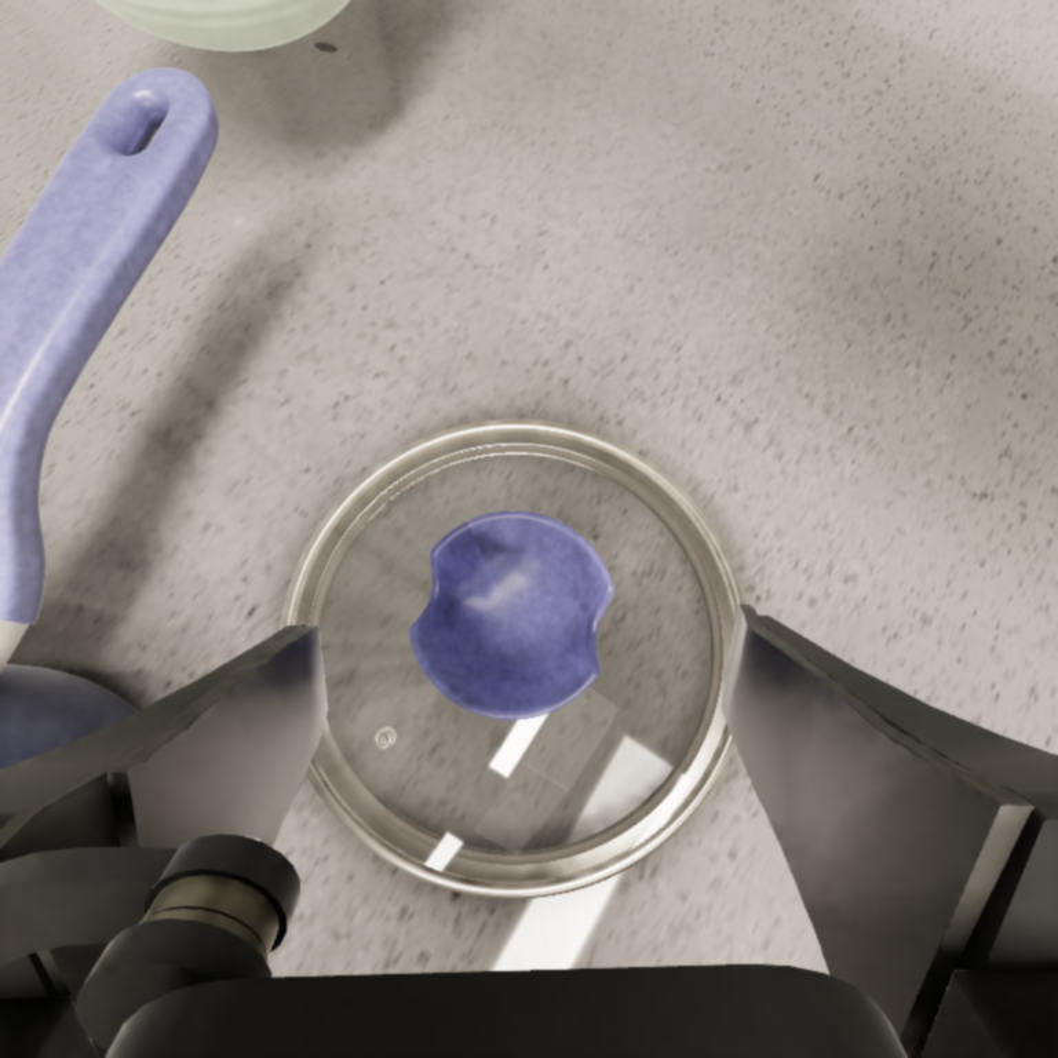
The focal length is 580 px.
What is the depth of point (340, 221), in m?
0.276
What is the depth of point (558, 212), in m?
0.278
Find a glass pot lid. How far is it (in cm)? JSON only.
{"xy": [509, 774], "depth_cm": 18.3}
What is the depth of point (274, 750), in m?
0.098
